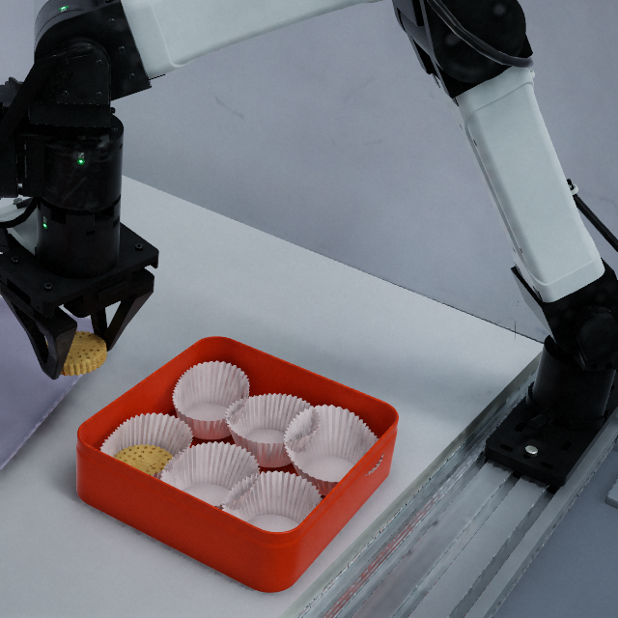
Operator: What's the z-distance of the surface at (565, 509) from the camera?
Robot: 86.7 centimeters.
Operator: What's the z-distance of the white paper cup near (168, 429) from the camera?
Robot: 85.0 centimeters.
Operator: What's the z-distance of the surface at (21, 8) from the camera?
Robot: 133.4 centimeters.
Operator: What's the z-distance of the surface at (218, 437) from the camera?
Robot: 88.0 centimeters.
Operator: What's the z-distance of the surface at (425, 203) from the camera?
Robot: 114.6 centimeters.
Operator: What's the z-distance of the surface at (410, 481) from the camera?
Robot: 86.6 centimeters.
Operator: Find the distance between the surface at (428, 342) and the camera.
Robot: 105.4 centimeters.
